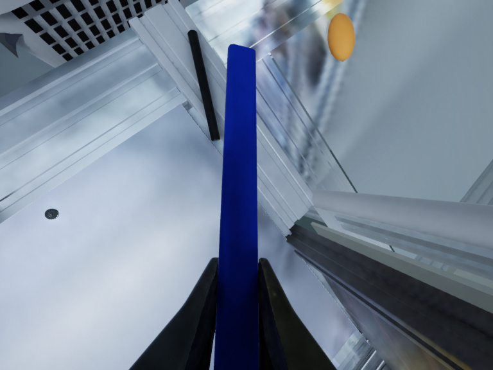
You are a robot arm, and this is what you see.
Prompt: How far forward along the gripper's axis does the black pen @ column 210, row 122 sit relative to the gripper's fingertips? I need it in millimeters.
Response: 148 mm

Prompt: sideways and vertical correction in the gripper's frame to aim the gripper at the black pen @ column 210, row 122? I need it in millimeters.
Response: left by 35 mm, then up by 52 mm

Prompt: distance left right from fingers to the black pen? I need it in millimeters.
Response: left by 35 mm

